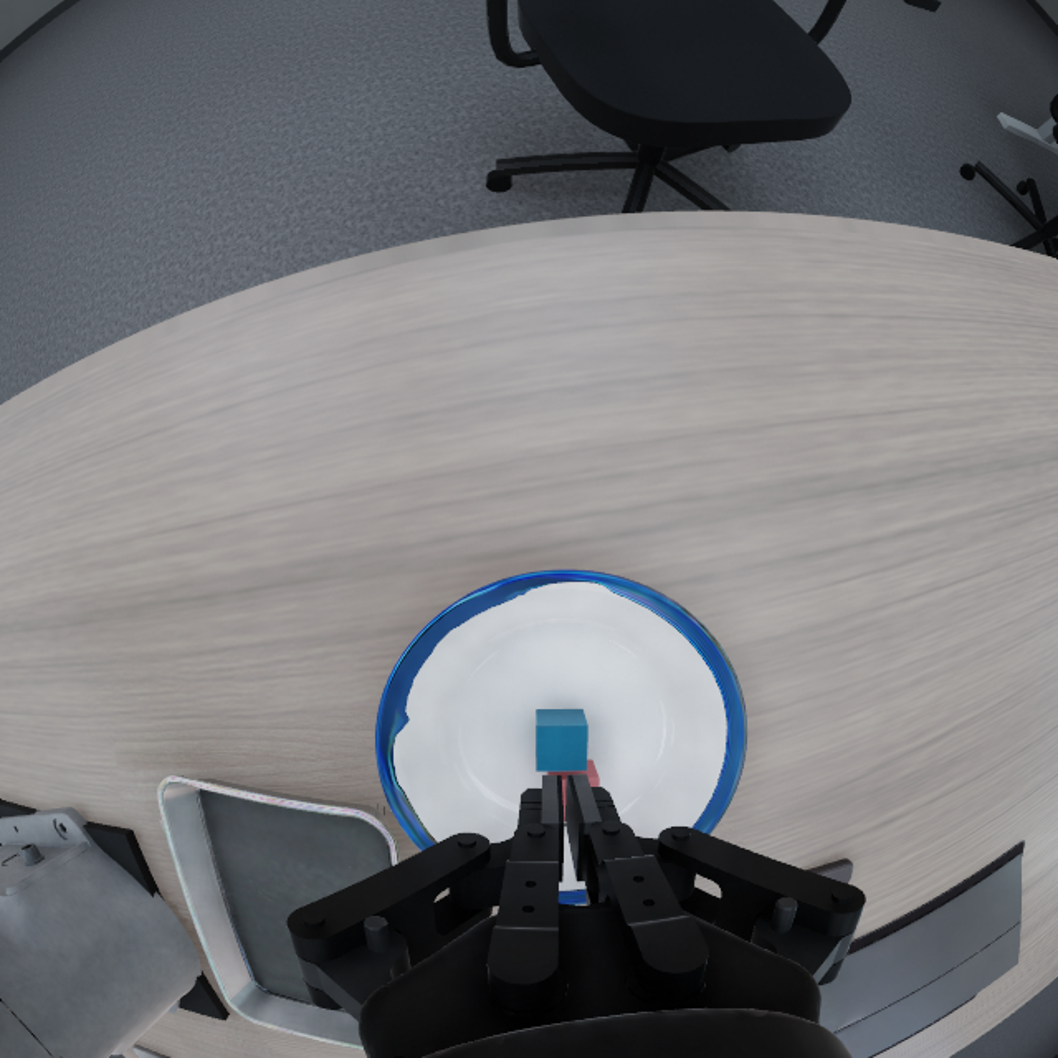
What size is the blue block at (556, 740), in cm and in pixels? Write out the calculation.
True size ≈ 2.0 cm
Opposite edges: (535, 740), (588, 740)
Size in the image = 588 - 535 = 53 px
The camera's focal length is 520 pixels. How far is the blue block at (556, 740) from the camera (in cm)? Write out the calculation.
Depth = focal length * true size / size in the image = 520 * 2.0 / 53 = 19.6 cm
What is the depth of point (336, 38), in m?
1.00
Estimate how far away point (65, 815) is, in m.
0.21
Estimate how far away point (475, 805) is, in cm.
20.5
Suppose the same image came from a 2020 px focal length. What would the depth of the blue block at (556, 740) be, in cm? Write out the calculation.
Depth = focal length * true size / size in the image = 2020 * 2.0 / 53 = 76.2 cm
